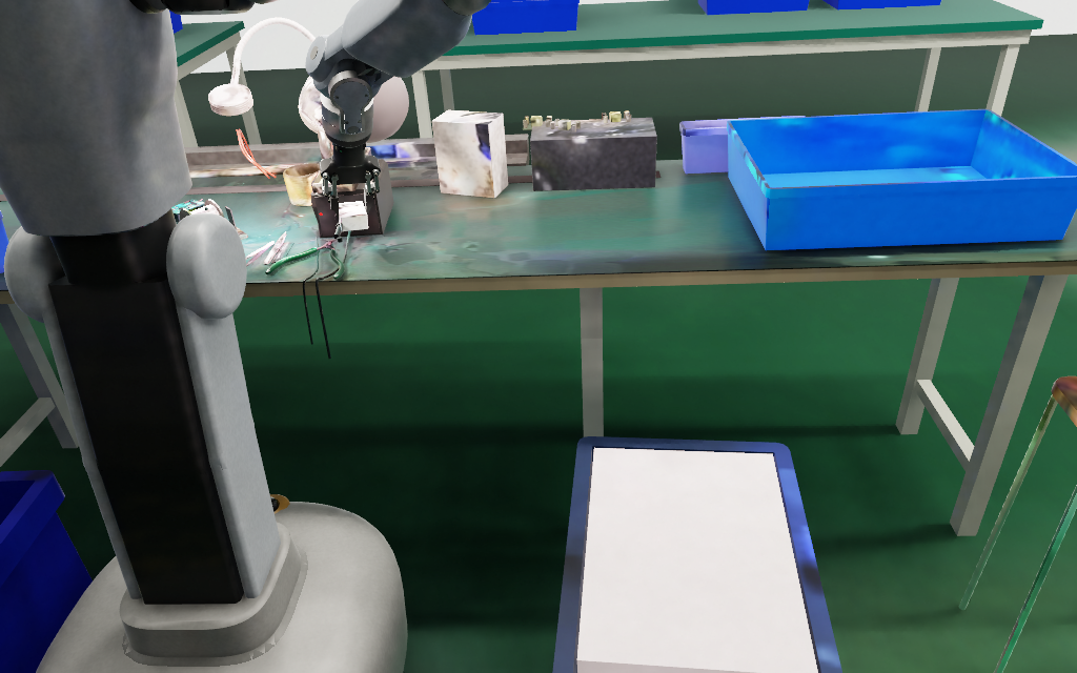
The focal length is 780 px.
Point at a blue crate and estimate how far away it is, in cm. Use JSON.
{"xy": [988, 199], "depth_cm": 122.8}
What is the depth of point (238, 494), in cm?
114.2
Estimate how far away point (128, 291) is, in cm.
100.2
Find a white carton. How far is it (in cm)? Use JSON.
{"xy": [459, 144], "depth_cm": 150.6}
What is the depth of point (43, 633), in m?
1.382
